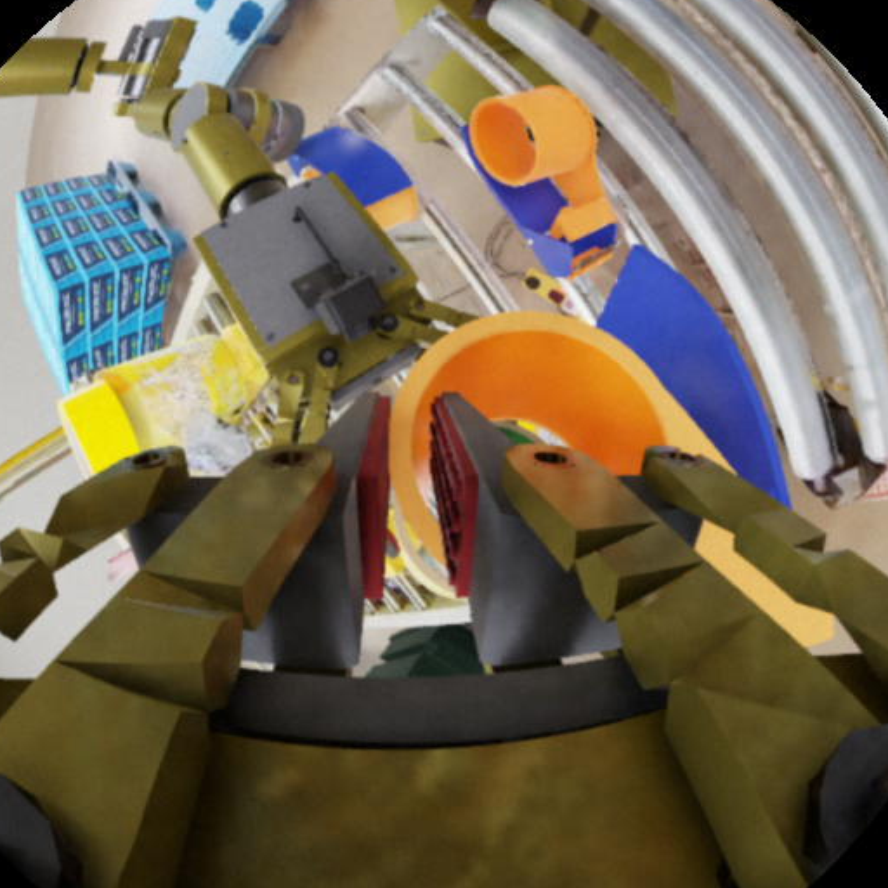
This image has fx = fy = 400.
On the wrist cam picture, the thin roller at (477, 51) is away from where the fingers aim, vertically, by 287 mm up.
To line up with the thin roller at (477, 51), the gripper must shift right.
The camera is separated from the thin roller at (477, 51) by 209 mm.
